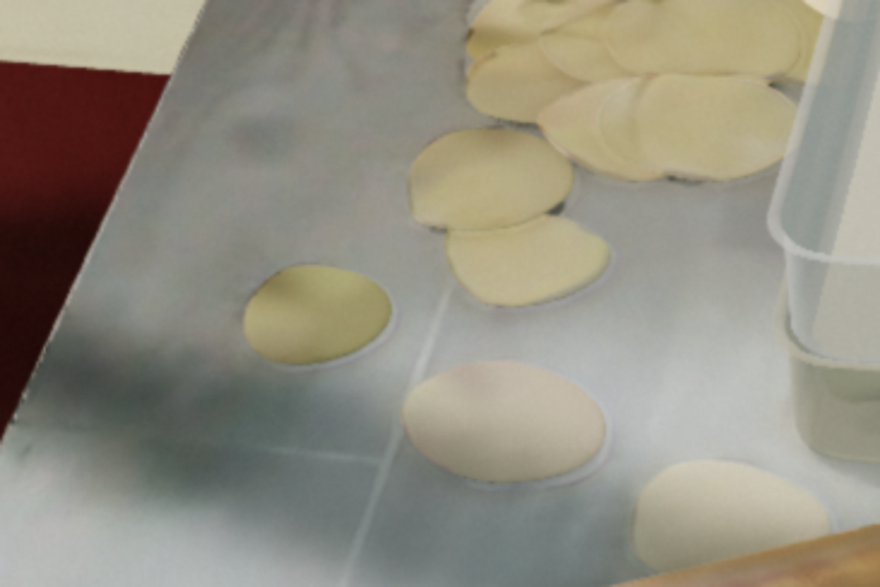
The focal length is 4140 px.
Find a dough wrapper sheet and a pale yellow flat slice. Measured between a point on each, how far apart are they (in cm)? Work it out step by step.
Dough wrapper sheet: pixel (679, 131), depth: about 159.7 cm
Pale yellow flat slice: pixel (503, 275), depth: about 154.2 cm
Difference in the image plane: about 9.0 cm
Depth difference = 159.7 - 154.2 = 5.5 cm
Straight-line distance = sqrt(difference in the image plane^2 + depth difference^2) = sqrt(9.0^2 + 5.5^2) = 10.5 cm
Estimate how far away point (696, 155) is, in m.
1.585
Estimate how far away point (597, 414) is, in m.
1.479
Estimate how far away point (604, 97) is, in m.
1.616
